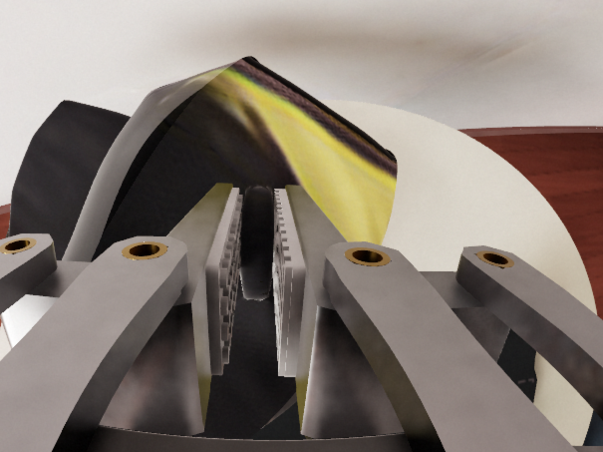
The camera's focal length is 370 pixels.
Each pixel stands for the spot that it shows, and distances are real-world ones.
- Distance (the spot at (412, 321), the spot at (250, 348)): 106 mm.
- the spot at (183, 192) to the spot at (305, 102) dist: 68 mm.
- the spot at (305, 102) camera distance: 151 mm.
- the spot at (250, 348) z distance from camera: 129 mm.
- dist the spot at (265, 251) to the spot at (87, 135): 218 mm.
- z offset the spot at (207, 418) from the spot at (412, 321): 99 mm.
